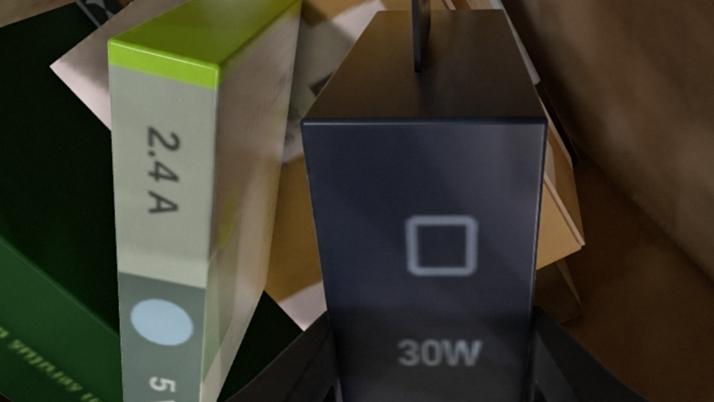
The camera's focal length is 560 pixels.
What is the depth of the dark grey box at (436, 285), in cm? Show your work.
True size ~ 3.6 cm
Endpoints: (321, 276), (533, 294)
Size in the image = sqrt((533 - 321)**2 + (294 - 276)**2) = 213 px
Depth = focal length * true size / size in the image = 560 * 3.6 / 213 = 9.5 cm
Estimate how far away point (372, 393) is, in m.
0.108
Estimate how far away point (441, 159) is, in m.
0.083
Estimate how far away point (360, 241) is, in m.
0.091
